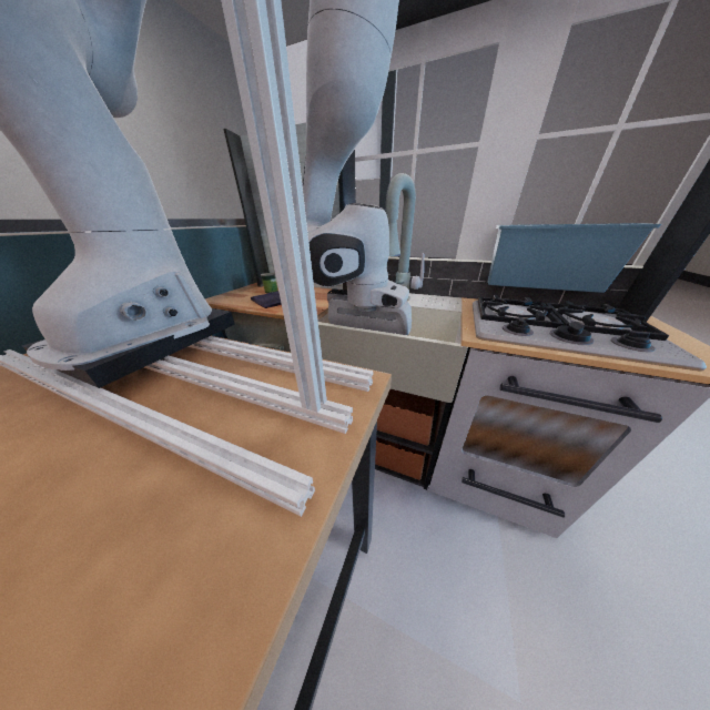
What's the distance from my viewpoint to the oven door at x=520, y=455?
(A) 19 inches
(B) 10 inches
(A) 19 inches

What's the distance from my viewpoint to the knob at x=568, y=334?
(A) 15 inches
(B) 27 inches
(A) 15 inches

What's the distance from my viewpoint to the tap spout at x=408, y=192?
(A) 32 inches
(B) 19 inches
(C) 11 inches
(B) 19 inches

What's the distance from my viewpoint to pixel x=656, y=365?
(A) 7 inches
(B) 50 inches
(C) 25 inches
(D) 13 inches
(D) 13 inches

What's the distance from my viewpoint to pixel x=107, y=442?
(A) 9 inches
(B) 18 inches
(A) 9 inches

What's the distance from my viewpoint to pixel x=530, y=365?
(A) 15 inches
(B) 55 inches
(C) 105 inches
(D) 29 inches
(A) 15 inches

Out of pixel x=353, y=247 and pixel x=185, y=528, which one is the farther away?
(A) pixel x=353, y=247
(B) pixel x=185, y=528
(A) pixel x=353, y=247

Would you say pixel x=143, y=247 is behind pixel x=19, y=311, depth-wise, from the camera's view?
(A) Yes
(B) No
(B) No

